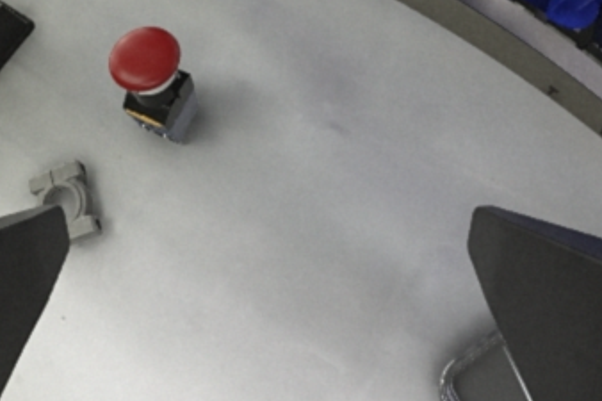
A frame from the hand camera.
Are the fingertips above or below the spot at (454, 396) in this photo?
Above
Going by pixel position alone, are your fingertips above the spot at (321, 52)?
Nope
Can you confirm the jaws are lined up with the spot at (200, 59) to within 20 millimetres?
Nope
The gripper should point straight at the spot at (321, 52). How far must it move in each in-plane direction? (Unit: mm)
Right 31 millimetres, up 25 millimetres
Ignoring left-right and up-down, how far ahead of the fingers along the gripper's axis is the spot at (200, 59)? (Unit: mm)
~215 millimetres
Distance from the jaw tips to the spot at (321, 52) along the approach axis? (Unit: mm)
~221 millimetres
